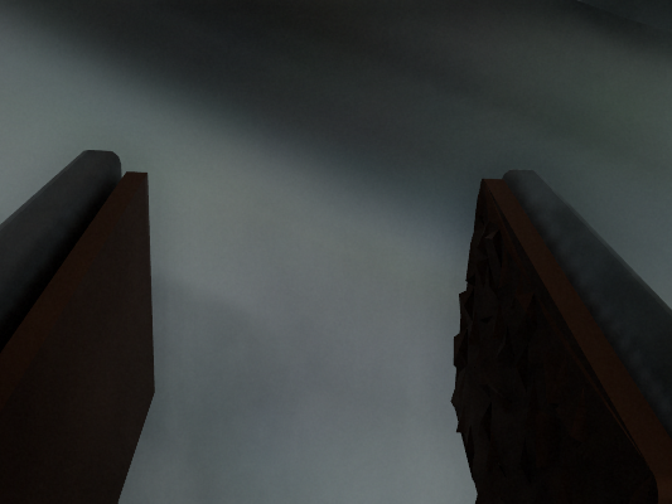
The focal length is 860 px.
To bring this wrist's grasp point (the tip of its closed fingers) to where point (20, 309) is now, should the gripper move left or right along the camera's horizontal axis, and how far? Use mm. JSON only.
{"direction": "left", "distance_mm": 17}

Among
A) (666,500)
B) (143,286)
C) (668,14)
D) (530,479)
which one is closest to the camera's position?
(666,500)

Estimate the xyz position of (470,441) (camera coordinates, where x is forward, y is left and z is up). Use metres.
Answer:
(0.080, -0.013, -0.018)

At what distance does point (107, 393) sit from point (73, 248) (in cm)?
1.2

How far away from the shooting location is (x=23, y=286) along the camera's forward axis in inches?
2.18

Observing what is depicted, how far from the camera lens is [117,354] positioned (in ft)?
0.234

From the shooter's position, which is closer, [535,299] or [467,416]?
[535,299]

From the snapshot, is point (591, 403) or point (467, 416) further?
point (467, 416)

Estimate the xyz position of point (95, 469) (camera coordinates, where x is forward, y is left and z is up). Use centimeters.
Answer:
(6.5, 1.8, -1.6)

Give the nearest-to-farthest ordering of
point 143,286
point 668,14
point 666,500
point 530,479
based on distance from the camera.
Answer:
point 666,500, point 530,479, point 143,286, point 668,14

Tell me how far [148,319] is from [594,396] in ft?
0.161

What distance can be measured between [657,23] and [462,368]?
0.171 feet

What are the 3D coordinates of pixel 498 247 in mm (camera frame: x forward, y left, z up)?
(73, -14, 0)

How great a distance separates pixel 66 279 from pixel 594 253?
3.8 cm

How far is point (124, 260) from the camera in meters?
0.072

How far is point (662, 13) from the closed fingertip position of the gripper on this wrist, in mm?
58

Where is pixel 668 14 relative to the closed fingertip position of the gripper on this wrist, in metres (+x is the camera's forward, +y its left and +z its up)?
(0.020, -0.044, 0.033)

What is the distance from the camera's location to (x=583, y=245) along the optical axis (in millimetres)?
65

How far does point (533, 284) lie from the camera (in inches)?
2.47

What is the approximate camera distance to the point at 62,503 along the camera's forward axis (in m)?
0.056

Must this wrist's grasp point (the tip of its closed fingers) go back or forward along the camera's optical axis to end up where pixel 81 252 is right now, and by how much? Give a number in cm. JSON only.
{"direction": "back", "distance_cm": 2.5}

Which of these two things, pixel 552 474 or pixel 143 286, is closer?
pixel 552 474

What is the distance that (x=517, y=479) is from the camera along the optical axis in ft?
0.206

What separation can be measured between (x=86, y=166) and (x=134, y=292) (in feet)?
0.039

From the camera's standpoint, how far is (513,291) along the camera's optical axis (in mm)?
66

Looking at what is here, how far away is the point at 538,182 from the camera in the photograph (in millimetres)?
79

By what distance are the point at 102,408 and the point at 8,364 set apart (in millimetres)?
20
